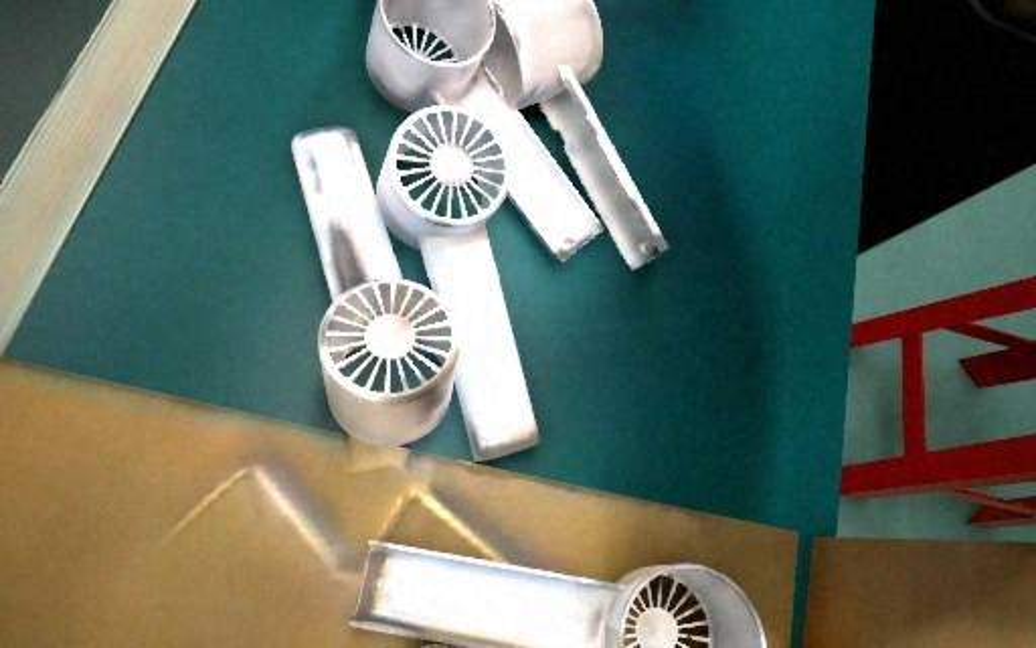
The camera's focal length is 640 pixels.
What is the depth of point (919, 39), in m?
0.44
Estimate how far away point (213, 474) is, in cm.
27.3
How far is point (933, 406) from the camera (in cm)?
127.8
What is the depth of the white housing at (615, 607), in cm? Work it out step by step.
True size ≈ 16.4 cm
Edges: (358, 589), (758, 618)
Size in the image = sqrt((758 - 358)^2 + (618 - 589)^2) = 401 px
Depth = focal length * true size / size in the image = 640 * 16.4 / 401 = 26.2 cm
